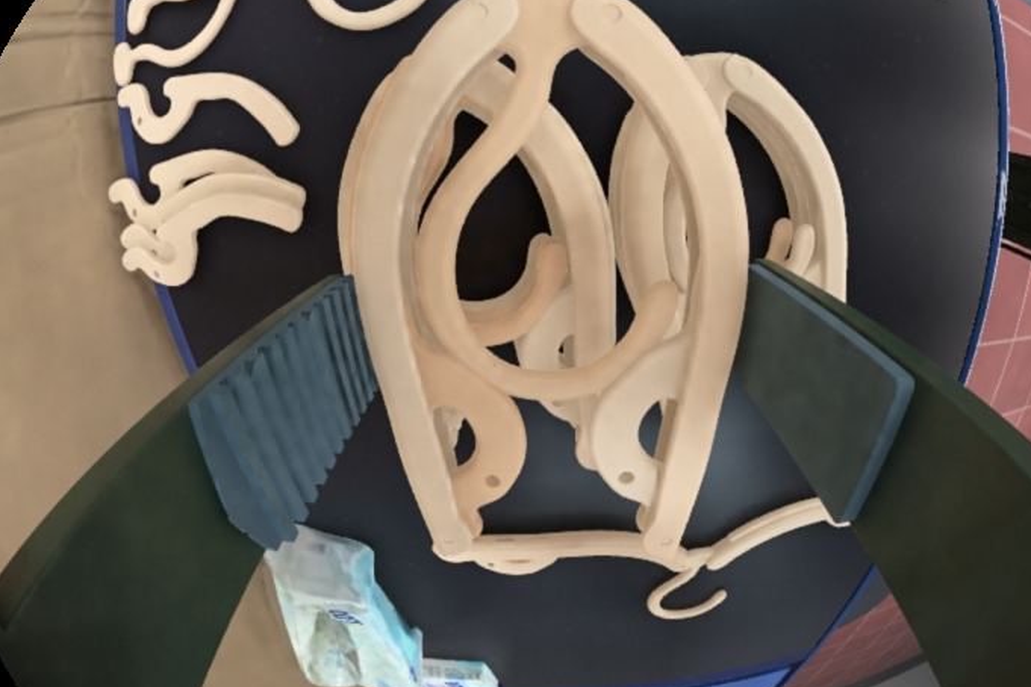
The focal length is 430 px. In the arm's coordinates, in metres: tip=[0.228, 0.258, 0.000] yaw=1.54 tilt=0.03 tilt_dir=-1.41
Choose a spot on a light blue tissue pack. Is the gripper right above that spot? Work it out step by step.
Light blue tissue pack: at (344, 636)
Going straight down, the gripper lands at: (553, 271)
Gap right in the image ≈ -0.121 m
Gap up in the image ≈ -0.187 m
Image right, in the arm's axes = (cos(yaw), sin(yaw)) = (cos(1.54), sin(1.54)) = (0.031, 1.000)
Image up, in the arm's axes = (-sin(yaw), cos(yaw)) = (-1.000, 0.031)
Move = gap right · image right + gap up · image up = -0.121 · (0.031, 1.000) + (-0.187) · (-1.000, 0.031) = (0.183, -0.127) m
New position = tip + move = (0.228, 0.258) + (0.183, -0.127) = (0.411, 0.131) m
Distance to move = √(0.183² + (-0.127)²) = 0.223 m
Lined up (within 0.02 m)? 0.223 ≥ 0.02, so no
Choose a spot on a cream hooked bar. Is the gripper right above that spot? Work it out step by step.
Cream hooked bar: at (214, 208)
Going straight down, the gripper lands at: (553, 271)
Gap right in the image ≈ -0.118 m
Gap up in the image ≈ 0.029 m
Image right, in the arm's axes = (cos(yaw), sin(yaw)) = (cos(1.54), sin(1.54)) = (0.031, 1.000)
Image up, in the arm's axes = (-sin(yaw), cos(yaw)) = (-1.000, 0.031)
Move = gap right · image right + gap up · image up = -0.118 · (0.031, 1.000) + 0.029 · (-1.000, 0.031) = (-0.033, -0.117) m
New position = tip + move = (0.228, 0.258) + (-0.033, -0.117) = (0.195, 0.141) m
Distance to move = √((-0.033)² + (-0.117)²) = 0.122 m
Lined up (within 0.02 m)? 0.122 ≥ 0.02, so no
